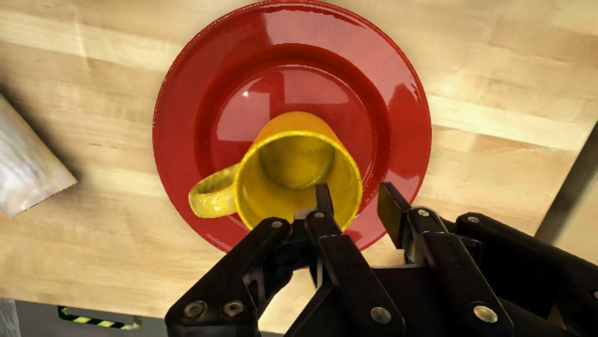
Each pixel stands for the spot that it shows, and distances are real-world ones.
measured distance the point at (353,260) to the point at (291,214)	0.15 m
depth reading for the point at (309,279)	0.34 m
the point at (291,214) camera depth	0.24 m
sensor-to-point at (218,5) distance	0.24 m
farther of the point at (582,194) and the point at (353,260)	the point at (582,194)
